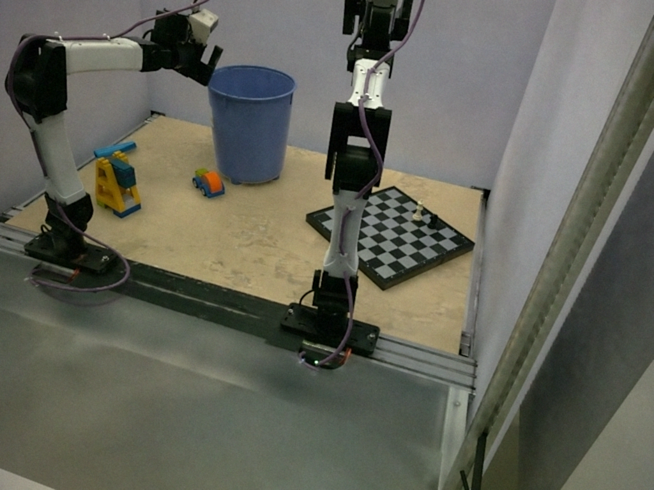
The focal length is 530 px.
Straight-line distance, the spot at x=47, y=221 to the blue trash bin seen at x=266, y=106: 0.6 m.
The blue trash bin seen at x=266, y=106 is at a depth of 1.4 m.
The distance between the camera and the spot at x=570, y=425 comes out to 0.8 m.
